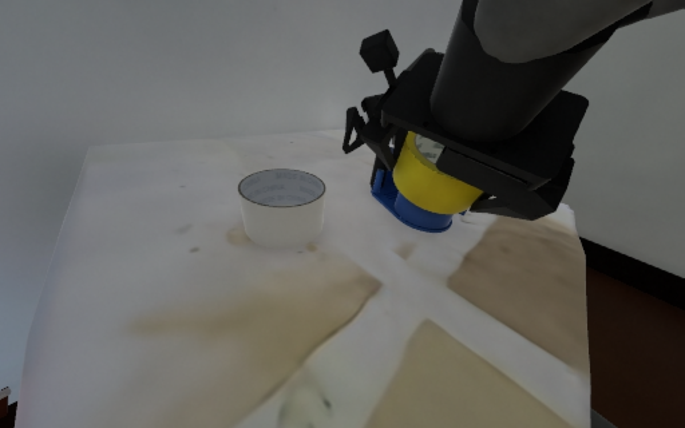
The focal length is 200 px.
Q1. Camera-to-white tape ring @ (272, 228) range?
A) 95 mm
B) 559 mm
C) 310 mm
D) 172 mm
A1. D

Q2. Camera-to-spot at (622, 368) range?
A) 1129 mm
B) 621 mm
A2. B

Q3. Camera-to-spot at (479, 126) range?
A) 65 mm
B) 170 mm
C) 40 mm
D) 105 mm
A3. D

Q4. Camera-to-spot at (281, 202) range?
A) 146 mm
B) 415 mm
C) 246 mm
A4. C

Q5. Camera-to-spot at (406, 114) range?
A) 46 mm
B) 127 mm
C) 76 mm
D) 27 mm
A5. B

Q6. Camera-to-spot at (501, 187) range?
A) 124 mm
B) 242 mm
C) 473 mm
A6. A

